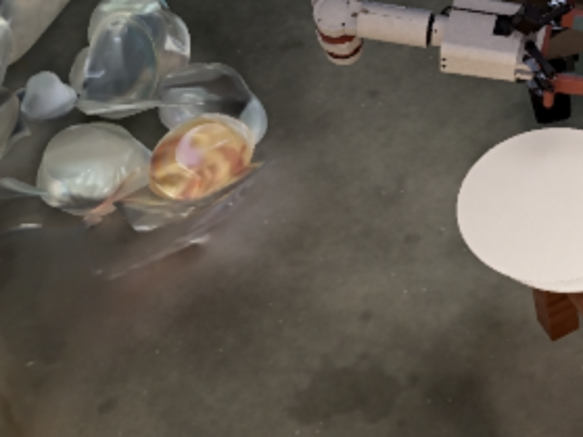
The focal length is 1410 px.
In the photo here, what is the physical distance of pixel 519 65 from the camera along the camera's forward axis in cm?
146.5

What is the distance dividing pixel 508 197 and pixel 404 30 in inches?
8.32

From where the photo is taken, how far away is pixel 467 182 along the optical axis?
60.19 inches

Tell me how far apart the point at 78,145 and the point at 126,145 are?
6.7cm

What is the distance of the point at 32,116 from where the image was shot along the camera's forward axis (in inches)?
85.58

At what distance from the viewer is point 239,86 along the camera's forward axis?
2.033 metres

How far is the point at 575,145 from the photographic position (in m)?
1.525

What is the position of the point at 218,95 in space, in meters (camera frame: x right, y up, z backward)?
(-0.103, 0.174, -2.004)

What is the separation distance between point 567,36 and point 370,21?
0.319 metres

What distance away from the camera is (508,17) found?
1484 mm

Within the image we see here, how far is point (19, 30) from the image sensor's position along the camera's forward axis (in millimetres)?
2221

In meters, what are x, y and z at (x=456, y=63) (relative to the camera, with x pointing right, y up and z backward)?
(0.175, 0.164, -1.484)

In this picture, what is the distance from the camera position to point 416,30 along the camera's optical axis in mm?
1500

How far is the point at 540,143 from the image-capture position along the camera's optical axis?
1.538 m

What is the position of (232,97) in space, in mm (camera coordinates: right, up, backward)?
(-83, 173, -2018)
